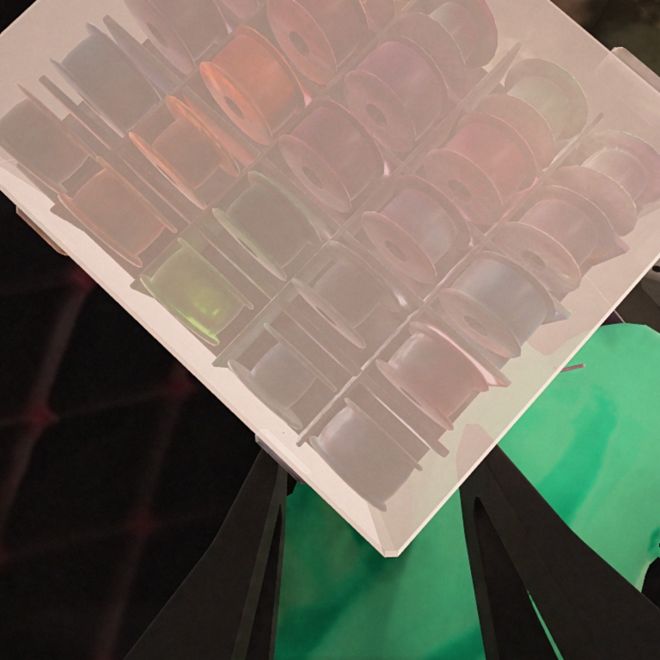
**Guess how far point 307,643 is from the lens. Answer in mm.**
132

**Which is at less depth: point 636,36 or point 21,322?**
point 21,322

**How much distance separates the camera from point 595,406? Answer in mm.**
146

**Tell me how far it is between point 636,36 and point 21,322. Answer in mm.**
1302

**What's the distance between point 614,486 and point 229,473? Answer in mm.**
118

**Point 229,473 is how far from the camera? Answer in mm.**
154

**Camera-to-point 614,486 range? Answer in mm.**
141

